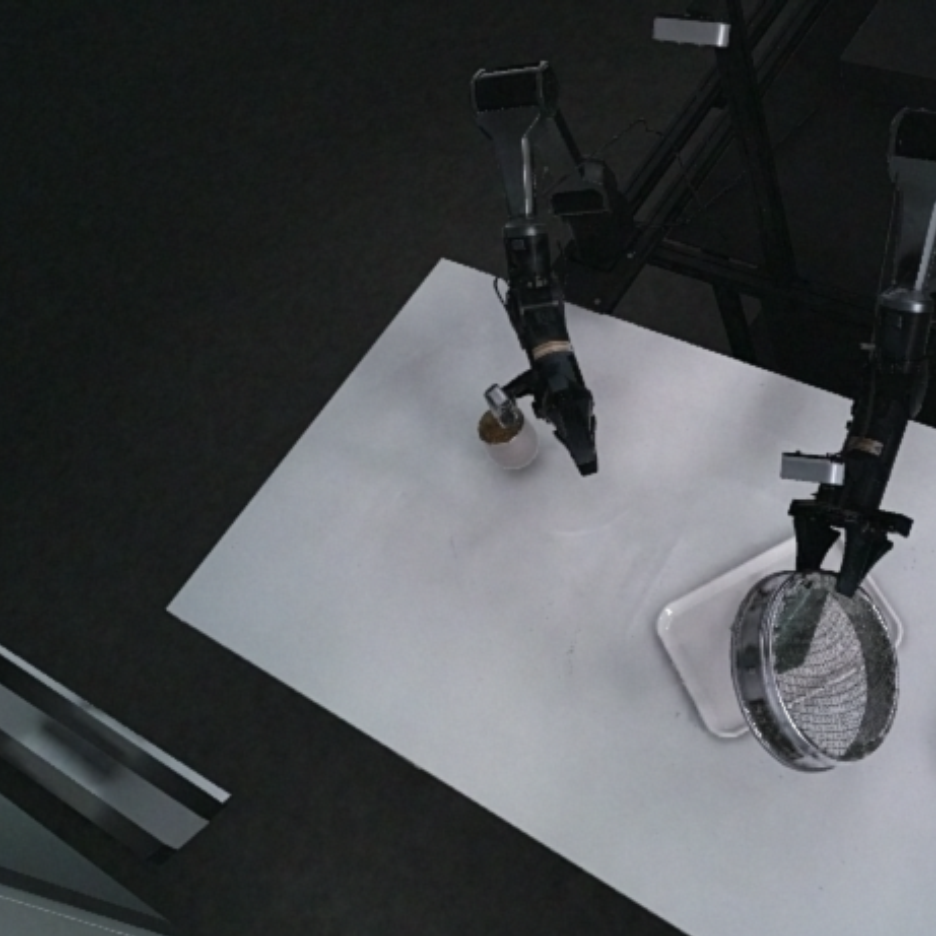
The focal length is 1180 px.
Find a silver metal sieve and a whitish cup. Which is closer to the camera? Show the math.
Silver metal sieve: at (768, 705), depth ~ 113.1 cm
Whitish cup: at (528, 437), depth ~ 161.7 cm
Compare the depths: 113.1 < 161.7
Closer: silver metal sieve
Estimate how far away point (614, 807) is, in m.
1.380
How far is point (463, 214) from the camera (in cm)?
306.9
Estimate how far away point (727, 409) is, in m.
1.624
